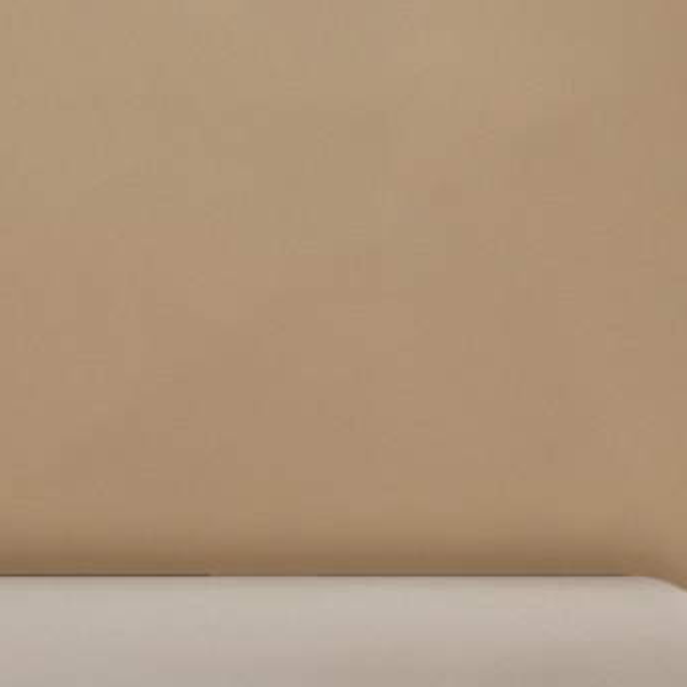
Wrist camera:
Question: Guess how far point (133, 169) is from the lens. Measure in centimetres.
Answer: roughly 23.3cm

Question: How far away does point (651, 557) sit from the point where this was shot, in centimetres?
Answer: roughly 24.6cm

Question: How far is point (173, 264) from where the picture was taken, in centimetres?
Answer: roughly 23.5cm

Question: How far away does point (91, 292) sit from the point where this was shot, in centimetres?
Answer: roughly 23.4cm

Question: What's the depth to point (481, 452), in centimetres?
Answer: roughly 24.2cm

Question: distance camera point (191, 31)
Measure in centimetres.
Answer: roughly 23.2cm

